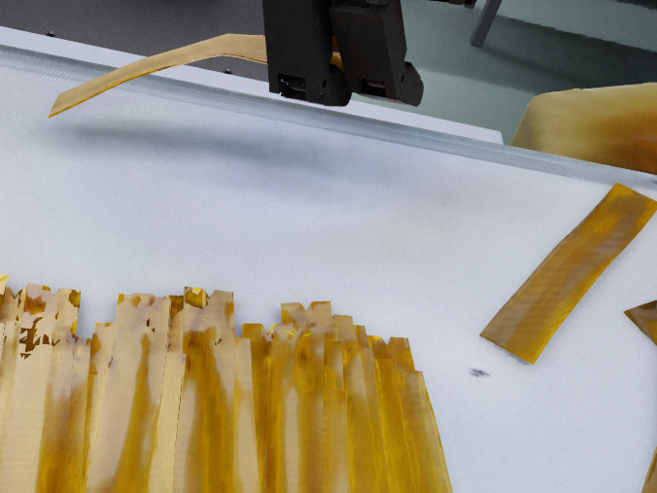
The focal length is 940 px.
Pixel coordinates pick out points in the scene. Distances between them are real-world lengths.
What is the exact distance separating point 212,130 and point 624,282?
26.4 cm

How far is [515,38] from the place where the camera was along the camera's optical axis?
2357 millimetres

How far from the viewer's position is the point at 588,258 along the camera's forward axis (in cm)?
56.6

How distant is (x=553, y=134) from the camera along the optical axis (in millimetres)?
1097

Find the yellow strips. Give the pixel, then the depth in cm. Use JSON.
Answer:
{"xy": [39, 445], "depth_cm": 38.2}

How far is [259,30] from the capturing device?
132.6 centimetres

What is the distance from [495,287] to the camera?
538mm

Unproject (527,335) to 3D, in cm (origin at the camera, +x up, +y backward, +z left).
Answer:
(-4.8, -50.9, -10.7)

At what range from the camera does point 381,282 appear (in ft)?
1.695

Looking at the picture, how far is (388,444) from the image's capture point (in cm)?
43.3

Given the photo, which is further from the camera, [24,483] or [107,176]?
[107,176]

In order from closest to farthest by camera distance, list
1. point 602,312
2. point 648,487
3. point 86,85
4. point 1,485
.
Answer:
point 1,485, point 648,487, point 86,85, point 602,312

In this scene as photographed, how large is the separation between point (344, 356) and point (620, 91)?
84.3 centimetres

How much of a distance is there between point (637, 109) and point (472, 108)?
0.943 meters

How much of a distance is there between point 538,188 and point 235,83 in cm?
61.0

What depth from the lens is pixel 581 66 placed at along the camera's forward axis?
2.339 m

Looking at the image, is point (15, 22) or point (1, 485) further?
point (15, 22)

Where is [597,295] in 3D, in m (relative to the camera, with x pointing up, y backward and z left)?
(-0.029, -0.556, -0.157)
